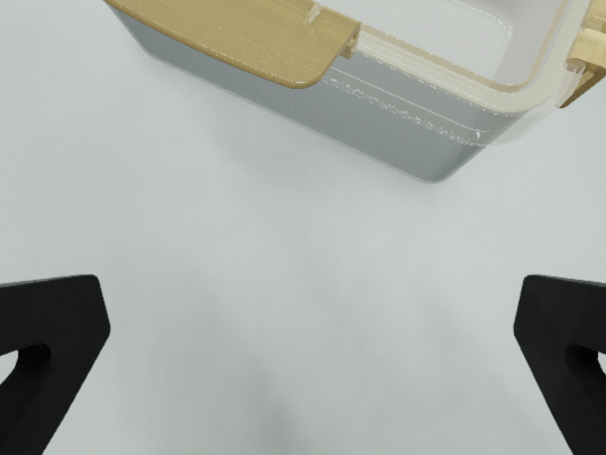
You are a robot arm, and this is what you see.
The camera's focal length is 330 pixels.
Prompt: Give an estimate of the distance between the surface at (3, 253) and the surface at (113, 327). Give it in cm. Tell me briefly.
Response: Best guess: 6.2 cm.

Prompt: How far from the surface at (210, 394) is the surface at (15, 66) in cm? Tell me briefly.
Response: Just about 18.6 cm.

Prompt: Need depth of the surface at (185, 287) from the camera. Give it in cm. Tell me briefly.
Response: Estimated at 15.2 cm.

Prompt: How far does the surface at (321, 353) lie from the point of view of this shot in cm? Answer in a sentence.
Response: I'd say 14.3 cm.

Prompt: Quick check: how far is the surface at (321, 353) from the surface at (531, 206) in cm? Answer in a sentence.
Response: My estimate is 11.7 cm.

